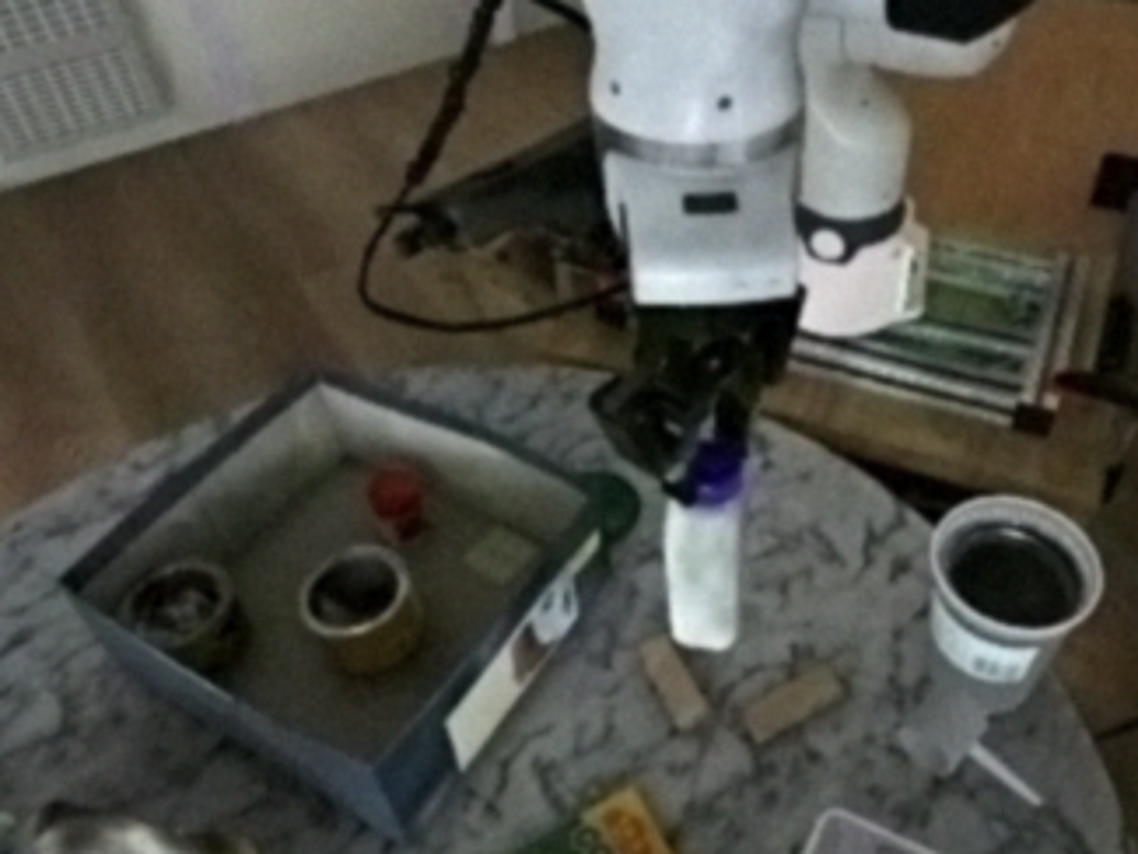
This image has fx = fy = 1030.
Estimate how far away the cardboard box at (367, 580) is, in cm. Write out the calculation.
Actual size ≈ 33.7 cm
Edges: (184, 465), (531, 683)
Size in pixels = √((531 - 184)² + (683 - 465)²) = 410 px
Depth = focal length · actual size / size in pixels = 1030 · 33.7 / 410 = 84.7 cm
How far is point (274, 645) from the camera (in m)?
0.839
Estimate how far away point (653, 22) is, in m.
0.360
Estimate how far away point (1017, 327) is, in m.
1.102
